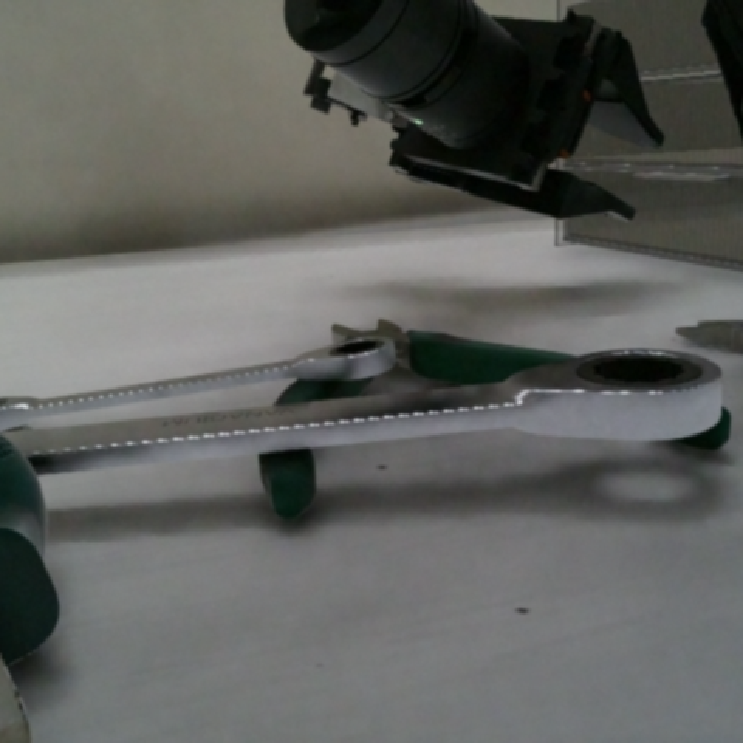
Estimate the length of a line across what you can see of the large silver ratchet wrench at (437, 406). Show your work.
Physical size ≈ 16.5 cm
Edge pixels: (32, 429), (721, 390)
Apparent size = √((721 - 32)² + (429 - 390)²) = 690 px
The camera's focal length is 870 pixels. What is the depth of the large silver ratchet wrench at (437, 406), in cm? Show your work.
Depth = focal length · physical size / apparent size = 870 · 16.5 / 690 = 20.8 cm
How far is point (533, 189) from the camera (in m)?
0.405
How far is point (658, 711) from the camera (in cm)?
13.4
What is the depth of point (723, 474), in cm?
22.0
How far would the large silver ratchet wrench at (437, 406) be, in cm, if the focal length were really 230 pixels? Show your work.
Depth = focal length · physical size / apparent size = 230 · 16.5 / 690 = 5.5 cm
